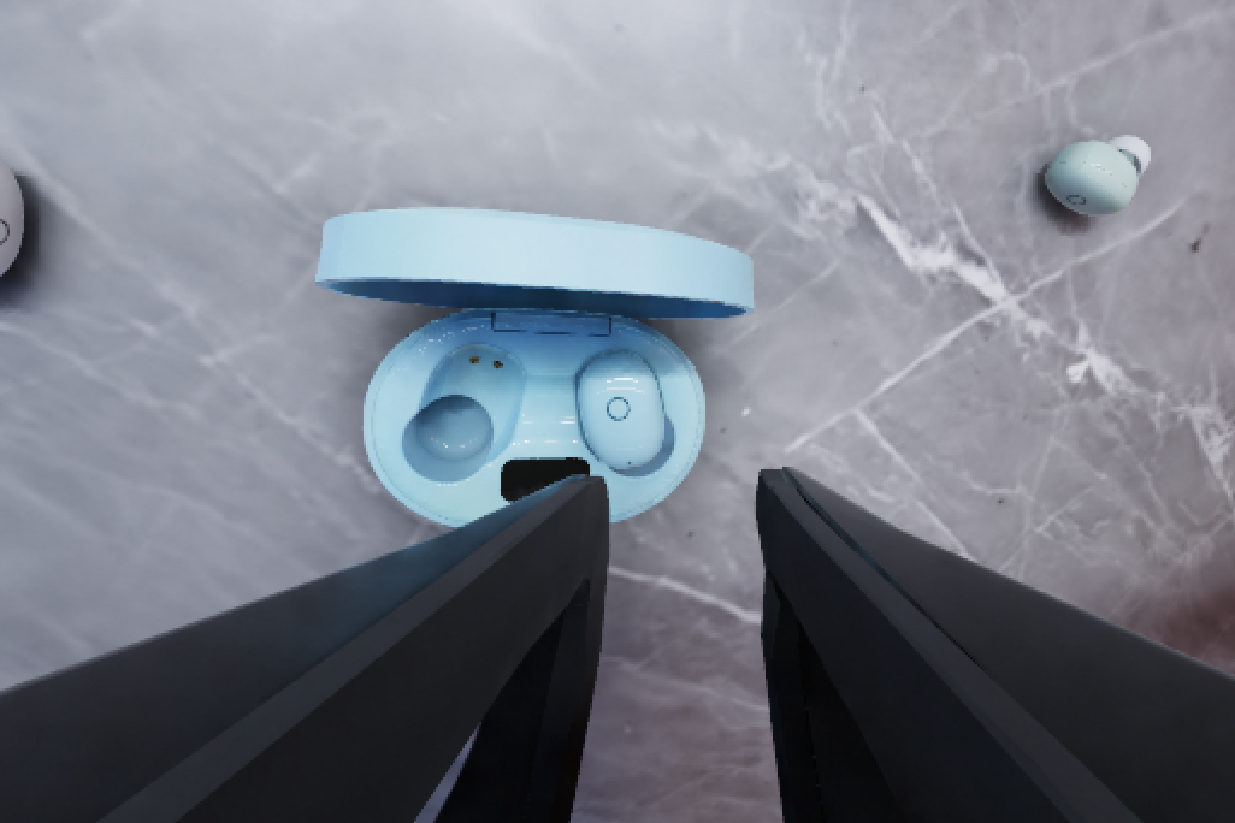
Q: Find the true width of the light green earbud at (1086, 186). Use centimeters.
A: Approximately 1.9 cm.
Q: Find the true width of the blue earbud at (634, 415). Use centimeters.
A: Approximately 1.5 cm.
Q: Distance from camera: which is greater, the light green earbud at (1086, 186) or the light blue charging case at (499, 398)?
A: The light green earbud, by depth.
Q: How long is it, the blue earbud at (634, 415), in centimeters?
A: Around 2.1 cm long.
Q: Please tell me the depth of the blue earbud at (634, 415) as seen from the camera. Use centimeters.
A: Around 9.5 cm.
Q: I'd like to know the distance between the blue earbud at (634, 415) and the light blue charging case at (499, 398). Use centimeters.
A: Looks like 2.7 cm.
